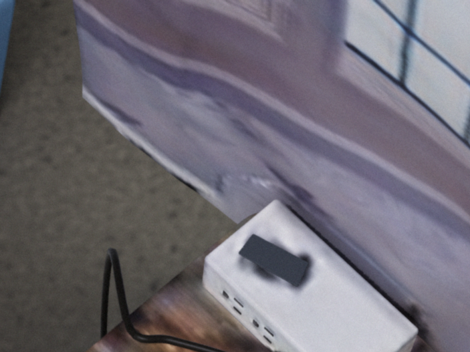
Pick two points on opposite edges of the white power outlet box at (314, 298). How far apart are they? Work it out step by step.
Actual size ≈ 8.1 cm
Edges: (266, 348), (348, 264)
Size in pixels = sqrt((348 - 266)^2 + (348 - 264)^2) = 117 px
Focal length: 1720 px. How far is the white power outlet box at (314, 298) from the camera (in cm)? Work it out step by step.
Distance from the camera = focal length * actual size / size in pixels = 1720 * 8.1 / 117 = 119.1 cm
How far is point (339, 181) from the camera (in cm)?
113.2
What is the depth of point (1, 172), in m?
2.239
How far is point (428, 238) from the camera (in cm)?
109.2
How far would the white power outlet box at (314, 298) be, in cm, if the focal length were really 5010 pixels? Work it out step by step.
Distance from the camera = focal length * actual size / size in pixels = 5010 * 8.1 / 117 = 346.8 cm
